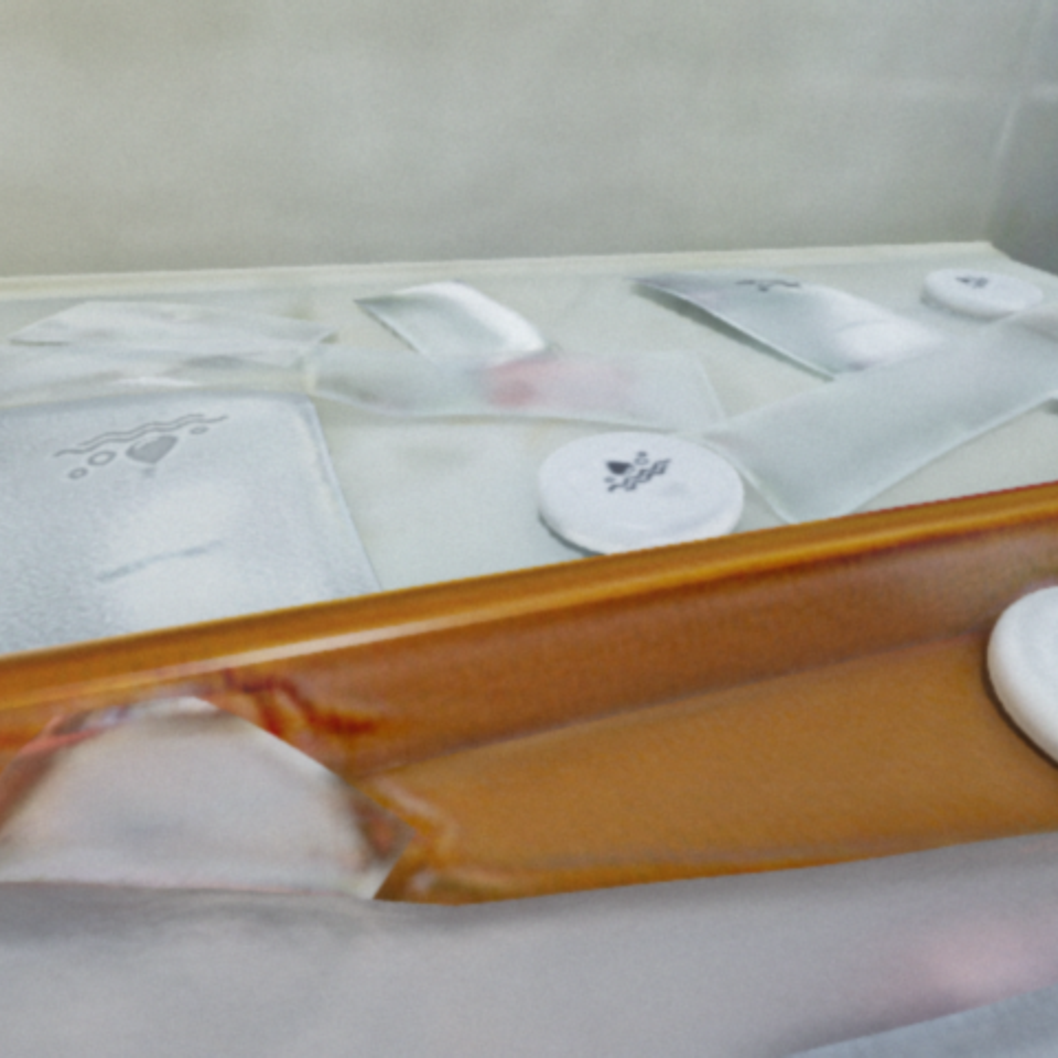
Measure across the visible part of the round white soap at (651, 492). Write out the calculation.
Physical span ≈ 4.0 cm
Endpoints: (535, 492), (742, 492)
Apparent span = 742 − 535 = 207 px
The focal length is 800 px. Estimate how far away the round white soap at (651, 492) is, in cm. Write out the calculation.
Depth = focal length × physical span ÷ apparent span = 800 × 4.0 ÷ 207 = 15.5 cm
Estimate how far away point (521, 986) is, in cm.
6.8
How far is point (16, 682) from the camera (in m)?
0.083
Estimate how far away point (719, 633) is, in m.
0.112
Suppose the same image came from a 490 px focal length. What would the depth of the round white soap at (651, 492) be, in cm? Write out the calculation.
Depth = focal length × physical span ÷ apparent span = 490 × 4.0 ÷ 207 = 9.5 cm
